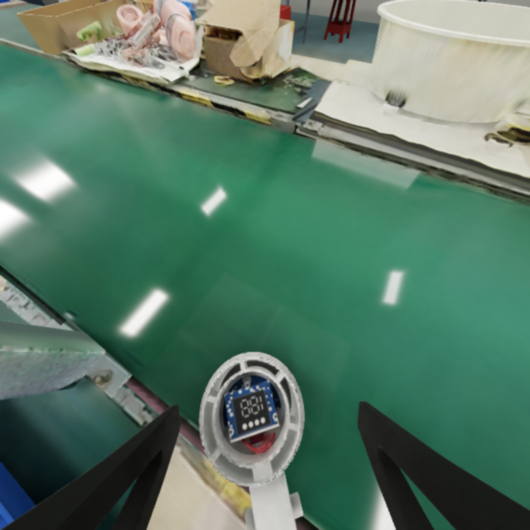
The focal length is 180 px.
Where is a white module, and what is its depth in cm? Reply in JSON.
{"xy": [244, 388], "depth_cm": 9.9}
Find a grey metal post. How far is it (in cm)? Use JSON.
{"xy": [38, 352], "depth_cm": 10.1}
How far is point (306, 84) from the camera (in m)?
0.393
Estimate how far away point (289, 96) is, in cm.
36.4
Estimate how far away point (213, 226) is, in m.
0.212
